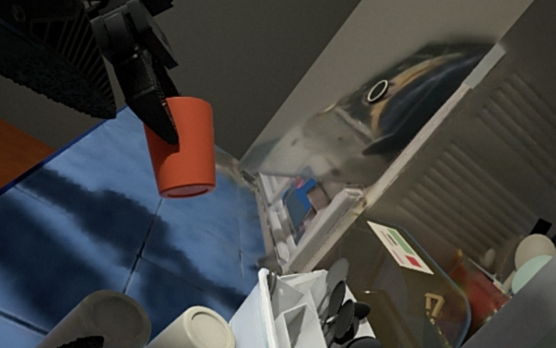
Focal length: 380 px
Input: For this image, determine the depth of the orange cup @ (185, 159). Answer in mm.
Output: about 350 mm
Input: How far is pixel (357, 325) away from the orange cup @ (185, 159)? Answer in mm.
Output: about 311 mm
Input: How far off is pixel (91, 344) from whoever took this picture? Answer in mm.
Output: about 155 mm
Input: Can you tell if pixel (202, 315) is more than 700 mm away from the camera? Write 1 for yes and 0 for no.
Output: 0
